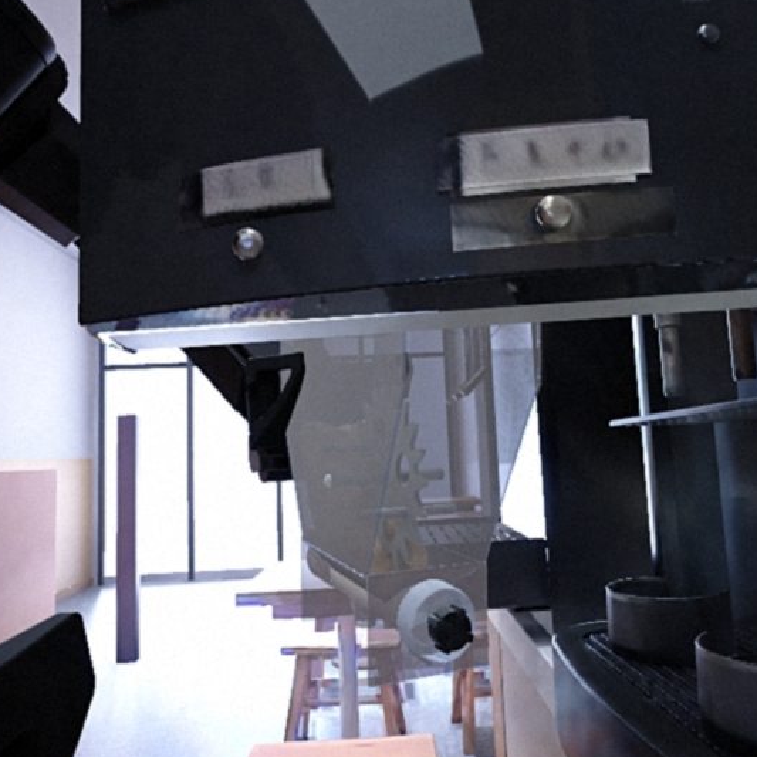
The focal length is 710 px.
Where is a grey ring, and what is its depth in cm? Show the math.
Position in the image: (646, 618)
Edges: (607, 621), (734, 621)
Size in the image = 734 − 607 = 127 px
True size ≈ 7.1 cm
Depth = focal length × true size / size in the image = 710 × 7.1 / 127 = 39.7 cm
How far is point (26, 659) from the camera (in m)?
0.085
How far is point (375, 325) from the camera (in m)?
0.234
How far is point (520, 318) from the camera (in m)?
0.235
